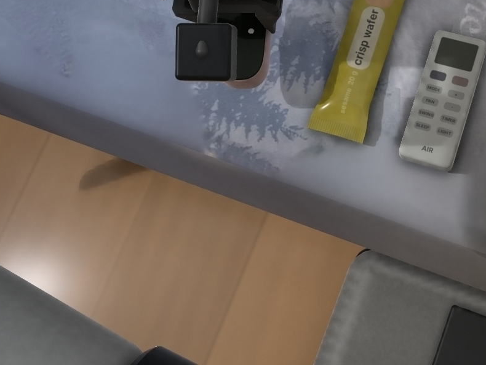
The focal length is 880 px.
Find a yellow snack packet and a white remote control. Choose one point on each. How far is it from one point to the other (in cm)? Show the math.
Yellow snack packet: pixel (378, 6), depth ≈ 79.6 cm
White remote control: pixel (446, 123), depth ≈ 75.5 cm
Difference in the image plane ≈ 11.9 cm
Depth difference = 79.6 - 75.5 = 4.1 cm
Total distance = sqrt(difference in the image plane^2 + depth difference^2) = sqrt(11.9^2 + 4.1^2) = 12.6 cm
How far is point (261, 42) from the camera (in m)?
0.74
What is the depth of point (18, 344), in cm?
35.6
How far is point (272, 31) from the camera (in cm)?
76.1
